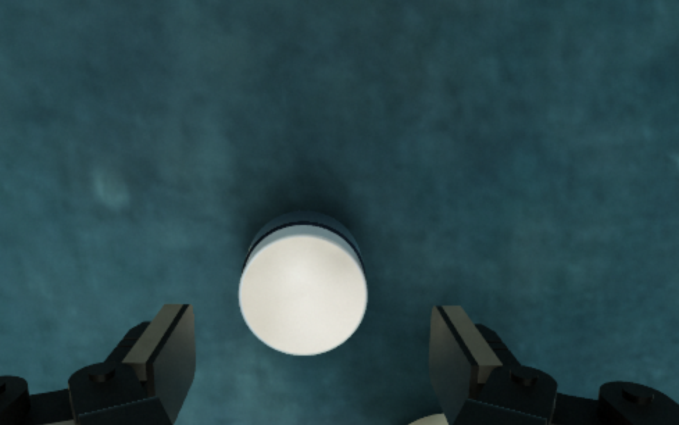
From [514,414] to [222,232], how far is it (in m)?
0.135

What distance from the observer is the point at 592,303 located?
21.4 centimetres

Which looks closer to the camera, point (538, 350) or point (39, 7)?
point (39, 7)

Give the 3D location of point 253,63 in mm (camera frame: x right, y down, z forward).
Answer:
(-29, -50, 190)

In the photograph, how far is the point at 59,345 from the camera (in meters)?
0.207

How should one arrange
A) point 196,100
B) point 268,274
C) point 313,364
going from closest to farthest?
point 268,274, point 196,100, point 313,364

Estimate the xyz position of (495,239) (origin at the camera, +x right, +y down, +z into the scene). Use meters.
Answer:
(0.056, 0.010, 0.207)

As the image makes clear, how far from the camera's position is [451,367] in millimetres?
130

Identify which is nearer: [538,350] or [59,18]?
[59,18]

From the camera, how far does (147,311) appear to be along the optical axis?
20.6cm

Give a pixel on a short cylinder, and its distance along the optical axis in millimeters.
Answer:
(277,224), 185 millimeters

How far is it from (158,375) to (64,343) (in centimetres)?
11.3

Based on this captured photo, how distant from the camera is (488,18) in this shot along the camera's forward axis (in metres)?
0.191

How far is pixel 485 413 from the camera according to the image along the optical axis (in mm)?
87

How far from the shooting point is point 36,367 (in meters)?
0.208

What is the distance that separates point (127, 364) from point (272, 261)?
0.217 feet

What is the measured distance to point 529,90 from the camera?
0.196m

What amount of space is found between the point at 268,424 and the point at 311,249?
0.090m
